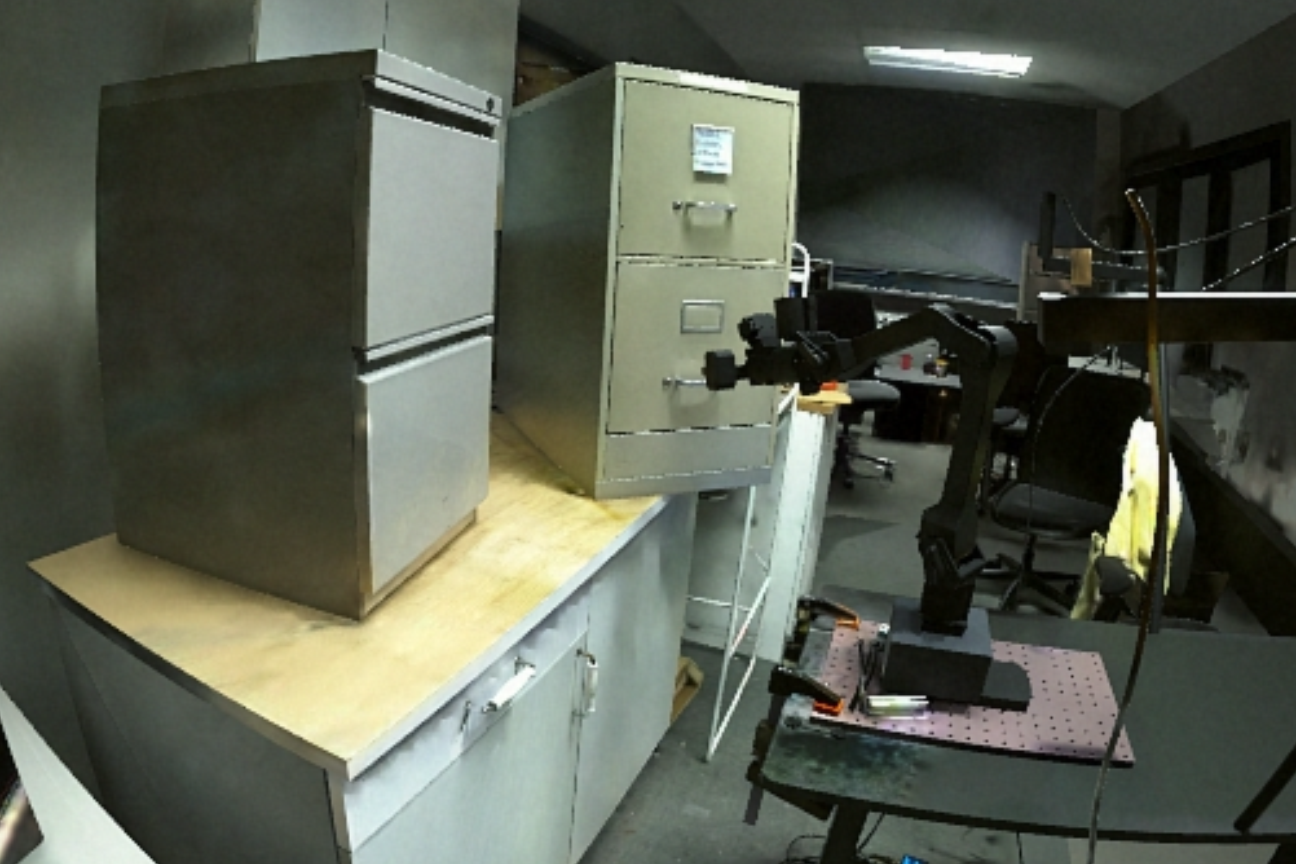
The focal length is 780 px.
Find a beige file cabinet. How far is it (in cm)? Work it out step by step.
Position in the image: (614, 192)
Edges: (636, 496), (654, 67)
Apparent size = sqrt((654 - 636)^2 + (496 - 67)^2) = 429 px
Physical size: about 76.8 cm
Distance from the camera = focal length * physical size / apparent size = 780 * 76.8 / 429 = 139.6 cm
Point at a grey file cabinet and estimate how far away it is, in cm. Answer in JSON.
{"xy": [358, 342], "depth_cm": 84.2}
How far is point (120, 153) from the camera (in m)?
0.917
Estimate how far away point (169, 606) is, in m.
0.877
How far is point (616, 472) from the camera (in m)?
1.381
